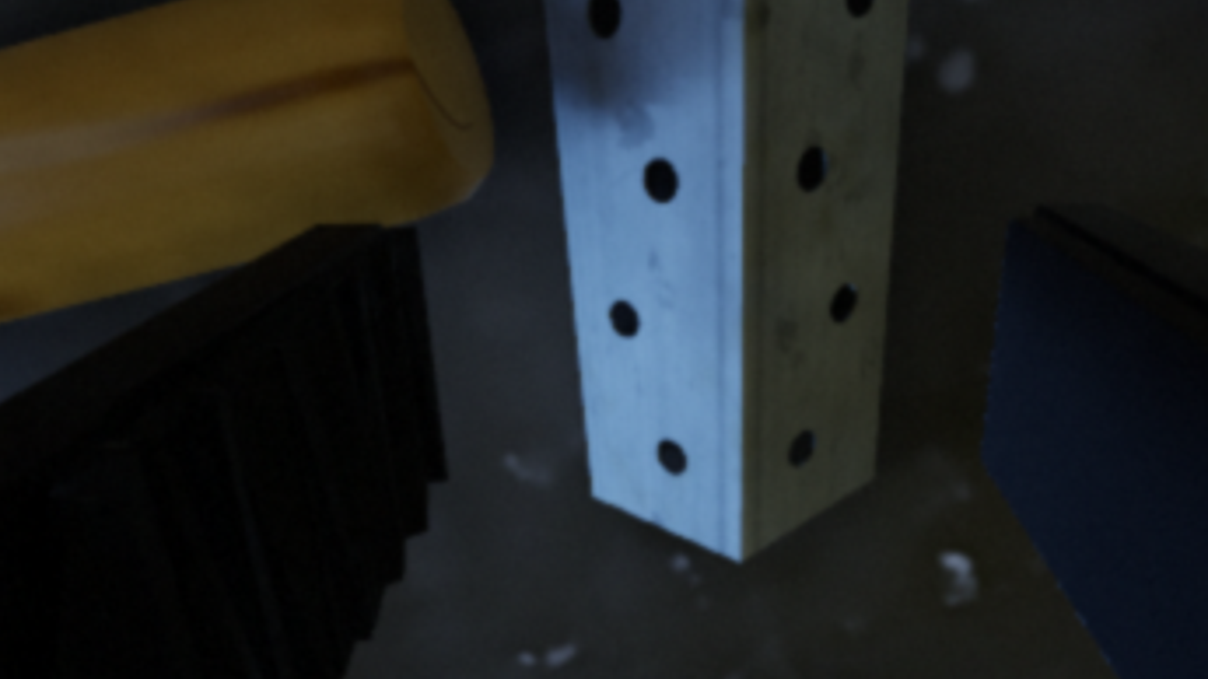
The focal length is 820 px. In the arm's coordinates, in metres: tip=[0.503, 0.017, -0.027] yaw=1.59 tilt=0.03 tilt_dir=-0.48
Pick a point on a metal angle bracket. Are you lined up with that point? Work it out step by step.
Metal angle bracket: at (758, 22)
Where the gripper would land: (708, 282)
Error right in the image ≈ 0.007 m
Error up in the image ≈ 0.030 m
Image right, in the arm's axes = (cos(yaw), sin(yaw)) = (cos(1.59), sin(1.59)) = (-0.019, 1.000)
Image up, in the arm's axes = (-sin(yaw), cos(yaw)) = (-1.000, -0.019)
Move = error right · image right + error up · image up = 0.007 · (-0.019, 1.000) + 0.030 · (-1.000, -0.019) = (-0.030, 0.006) m
Target = tip + move = (0.503, 0.017) + (-0.030, 0.006) = (0.473, 0.023) m
Length of the move = √((-0.030)² + 0.006²) = 0.031 m
Lined up (within 0.02 m)? 0.031 ≥ 0.02, so no
